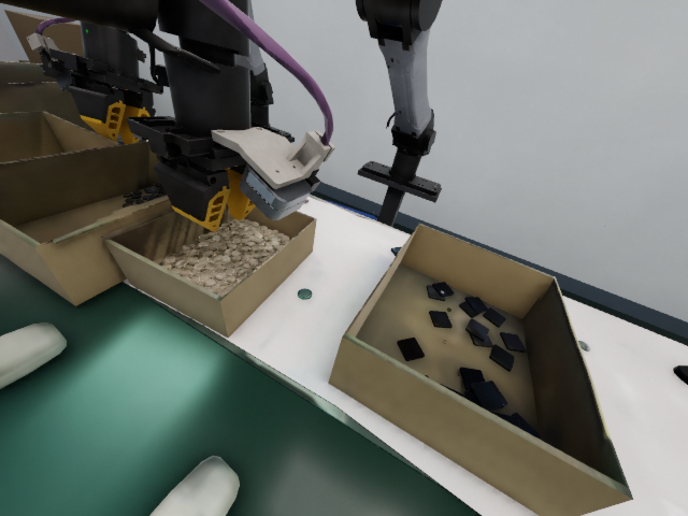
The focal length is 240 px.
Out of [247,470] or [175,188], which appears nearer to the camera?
[247,470]

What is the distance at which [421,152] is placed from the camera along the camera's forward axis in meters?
0.548

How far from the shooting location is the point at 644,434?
0.236 meters

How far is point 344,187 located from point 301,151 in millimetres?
2049

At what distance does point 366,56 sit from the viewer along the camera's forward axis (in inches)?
63.05

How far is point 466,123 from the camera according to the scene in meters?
1.552

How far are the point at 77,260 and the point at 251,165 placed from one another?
19.2 centimetres

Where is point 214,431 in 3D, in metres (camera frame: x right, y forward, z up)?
(-0.097, 0.182, -0.130)

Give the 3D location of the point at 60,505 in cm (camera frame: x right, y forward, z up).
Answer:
(-16.7, 14.3, -14.6)

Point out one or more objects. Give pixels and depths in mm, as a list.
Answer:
- white rounded bar [28,355]: 179 mm

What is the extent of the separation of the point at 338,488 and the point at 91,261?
287 millimetres

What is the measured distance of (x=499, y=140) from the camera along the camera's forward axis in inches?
59.99

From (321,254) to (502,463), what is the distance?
0.280 m

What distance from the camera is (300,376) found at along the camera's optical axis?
220 mm

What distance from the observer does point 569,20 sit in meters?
1.174

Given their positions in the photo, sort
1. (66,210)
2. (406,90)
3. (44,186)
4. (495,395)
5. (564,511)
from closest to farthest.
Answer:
(564,511) < (495,395) < (44,186) < (66,210) < (406,90)

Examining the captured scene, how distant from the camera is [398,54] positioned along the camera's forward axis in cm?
34.7

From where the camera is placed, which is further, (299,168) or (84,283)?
(84,283)
